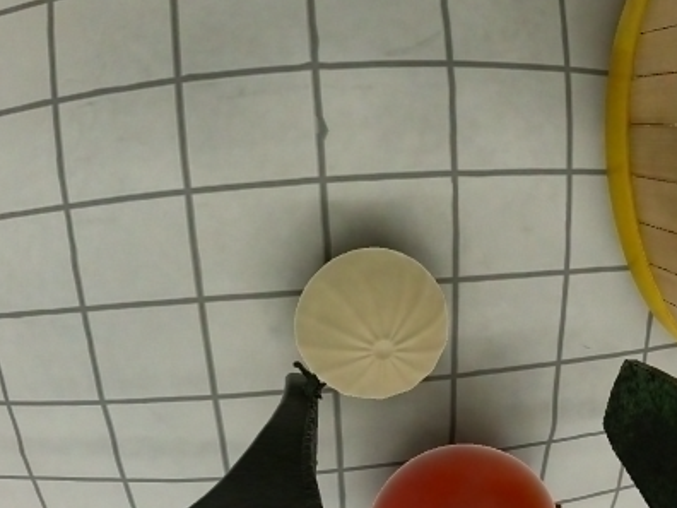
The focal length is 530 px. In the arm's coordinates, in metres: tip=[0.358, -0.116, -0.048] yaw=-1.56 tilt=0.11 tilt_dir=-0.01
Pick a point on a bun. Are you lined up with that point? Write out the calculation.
Bun: pixel (402, 325)
Where the gripper would land: (430, 331)
Error right in the image ~ -0.010 m
Error up in the image ~ 0.004 m
Image right, in the arm's axes = (cos(yaw), sin(yaw)) = (cos(-1.56), sin(-1.56)) = (0.011, -1.000)
Image up, in the arm's axes = (-sin(yaw), cos(yaw)) = (1.000, 0.011)
Move = error right * image right + error up * image up = -0.010 * (0.011, -1.000) + 0.004 * (1.000, 0.011) = (0.004, 0.010) m
Target = tip + move = (0.358, -0.116) + (0.004, 0.010) = (0.362, -0.106) m
Length of the move = sqrt(0.004**2 + 0.010**2) = 0.011 m
Lined up (within 0.02 m)? 0.011 < 0.02, so yes
